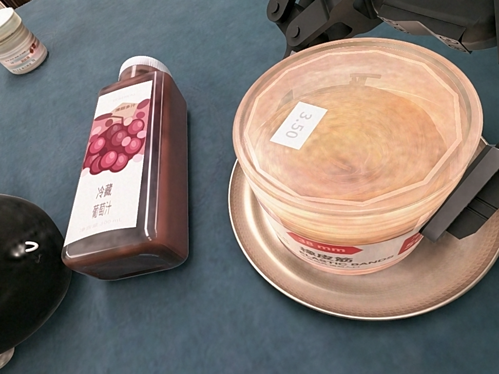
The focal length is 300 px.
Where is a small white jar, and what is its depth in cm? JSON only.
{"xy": [30, 52], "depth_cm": 33.7}
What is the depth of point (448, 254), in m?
0.140
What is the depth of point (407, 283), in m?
0.138
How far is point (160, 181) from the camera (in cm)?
16.1
